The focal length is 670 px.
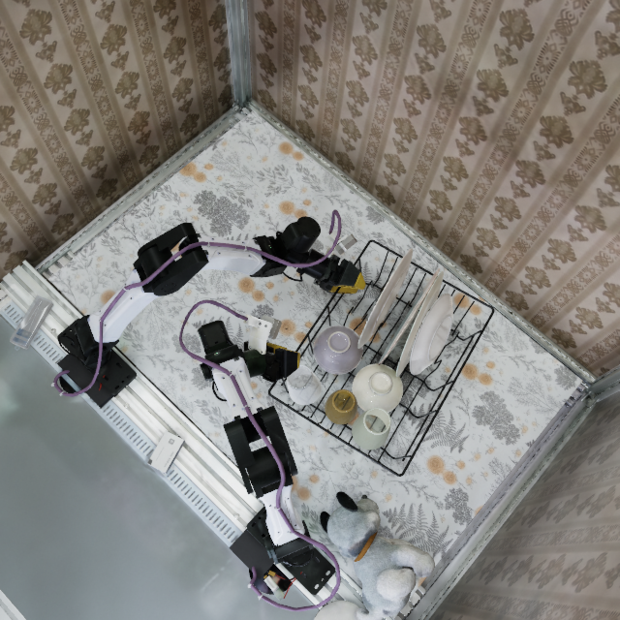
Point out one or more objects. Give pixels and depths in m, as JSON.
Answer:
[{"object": "clear plastic case", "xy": [41, 308], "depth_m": 1.566}, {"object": "small white box", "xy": [164, 456], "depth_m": 1.458}, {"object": "light purple bowl", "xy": [337, 342], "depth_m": 1.501}, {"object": "small white plate", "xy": [432, 346], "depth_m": 1.475}, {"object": "tall pale green cup", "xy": [371, 432], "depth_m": 1.377}]

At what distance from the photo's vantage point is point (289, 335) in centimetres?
159.4

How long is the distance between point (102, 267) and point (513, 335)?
40.10 inches

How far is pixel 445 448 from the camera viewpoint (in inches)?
59.64

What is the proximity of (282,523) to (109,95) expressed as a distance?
97.7 centimetres

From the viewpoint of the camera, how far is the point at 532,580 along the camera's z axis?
106.4 centimetres

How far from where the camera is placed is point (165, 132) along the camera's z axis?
1.720m

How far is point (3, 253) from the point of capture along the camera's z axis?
155.3 cm

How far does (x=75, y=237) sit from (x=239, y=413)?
854 mm

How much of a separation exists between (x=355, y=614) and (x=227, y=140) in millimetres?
1195

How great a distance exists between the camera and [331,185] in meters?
1.749

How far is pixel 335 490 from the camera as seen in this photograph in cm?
146.9

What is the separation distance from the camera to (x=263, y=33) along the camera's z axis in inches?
62.81

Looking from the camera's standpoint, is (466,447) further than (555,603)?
Yes

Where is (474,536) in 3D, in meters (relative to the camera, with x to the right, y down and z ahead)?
(0.368, 0.507, 1.496)

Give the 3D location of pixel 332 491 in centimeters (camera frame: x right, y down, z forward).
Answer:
(5.0, 40.0, 146.8)

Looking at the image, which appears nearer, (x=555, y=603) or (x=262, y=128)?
(x=555, y=603)
